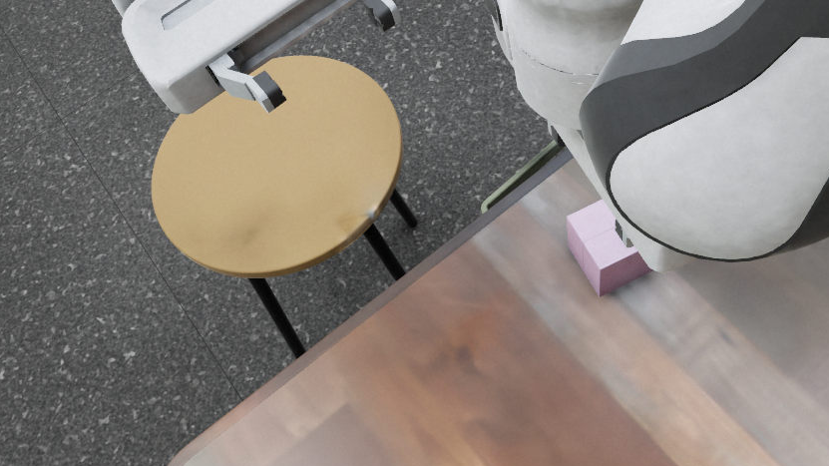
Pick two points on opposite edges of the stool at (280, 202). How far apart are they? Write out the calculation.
Physical size ≈ 30.5 cm
Opposite edges: (201, 265), (396, 112)
Apparent size = √((396 − 201)² + (265 − 112)²) = 248 px
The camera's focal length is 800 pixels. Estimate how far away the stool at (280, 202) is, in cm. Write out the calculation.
Distance = focal length × physical size / apparent size = 800 × 30.5 / 248 = 98.4 cm
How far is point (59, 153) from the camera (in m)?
1.660
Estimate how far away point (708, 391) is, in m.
0.556
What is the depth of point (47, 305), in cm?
148.3
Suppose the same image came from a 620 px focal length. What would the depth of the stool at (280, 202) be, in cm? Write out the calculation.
Distance = focal length × physical size / apparent size = 620 × 30.5 / 248 = 76.2 cm
